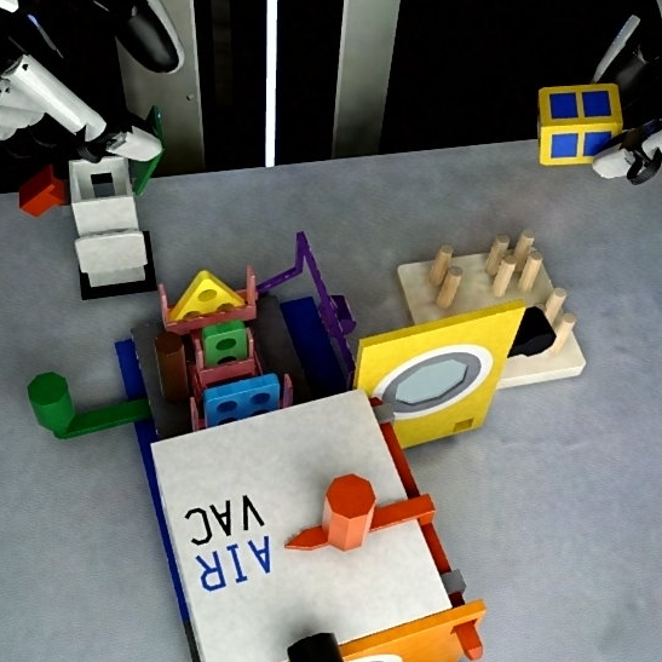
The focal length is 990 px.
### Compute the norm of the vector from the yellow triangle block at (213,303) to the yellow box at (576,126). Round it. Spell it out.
twenty-five centimetres

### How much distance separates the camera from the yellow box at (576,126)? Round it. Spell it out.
fifty-one centimetres

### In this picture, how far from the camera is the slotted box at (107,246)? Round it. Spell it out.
sixty-five centimetres

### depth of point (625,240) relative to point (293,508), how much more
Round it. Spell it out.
twenty-five centimetres

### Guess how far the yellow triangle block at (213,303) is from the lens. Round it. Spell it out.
sixty-three centimetres

